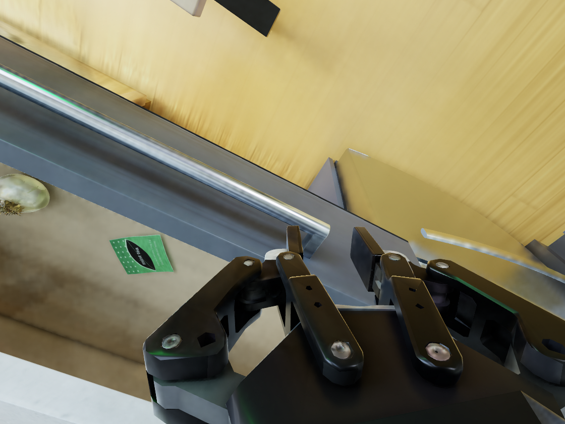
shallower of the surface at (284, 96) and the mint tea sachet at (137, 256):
the mint tea sachet at (137, 256)
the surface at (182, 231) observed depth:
21.4 centimeters
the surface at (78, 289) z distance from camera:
46.8 centimeters
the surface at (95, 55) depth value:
92.9 centimeters
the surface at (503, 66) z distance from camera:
86.4 centimeters
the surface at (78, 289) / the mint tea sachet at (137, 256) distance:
15.7 centimeters
